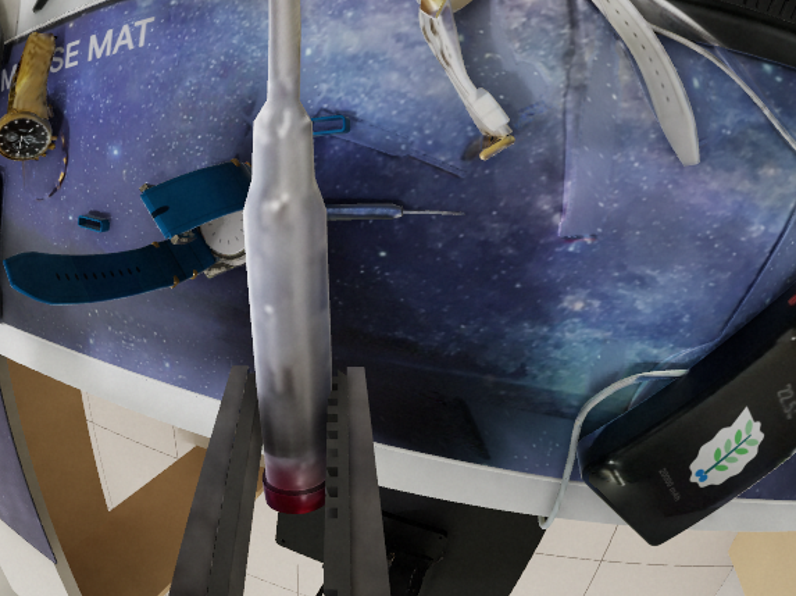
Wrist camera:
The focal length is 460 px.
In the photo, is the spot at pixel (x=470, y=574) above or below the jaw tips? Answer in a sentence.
In the photo, the spot at pixel (x=470, y=574) is below the jaw tips.
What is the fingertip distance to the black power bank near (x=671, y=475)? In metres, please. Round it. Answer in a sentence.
I estimate 0.20 m.
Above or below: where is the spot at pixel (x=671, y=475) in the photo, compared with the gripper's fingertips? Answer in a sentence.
The spot at pixel (x=671, y=475) appears below the gripper's fingertips in the photo.
